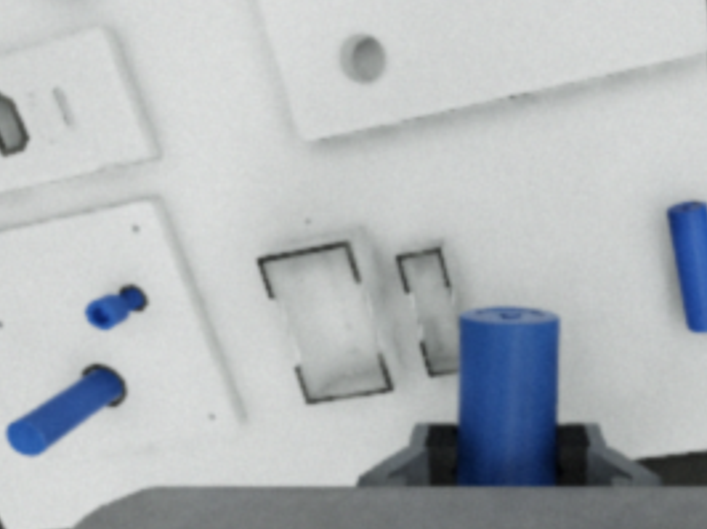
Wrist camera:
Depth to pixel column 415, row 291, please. 23.0 cm
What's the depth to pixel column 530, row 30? 17.7 cm
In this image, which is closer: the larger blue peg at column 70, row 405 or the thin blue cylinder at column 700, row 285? The thin blue cylinder
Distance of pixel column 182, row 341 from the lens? 27.2 cm
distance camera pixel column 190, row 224 26.2 cm
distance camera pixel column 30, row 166 26.7 cm
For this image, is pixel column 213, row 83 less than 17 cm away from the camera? No
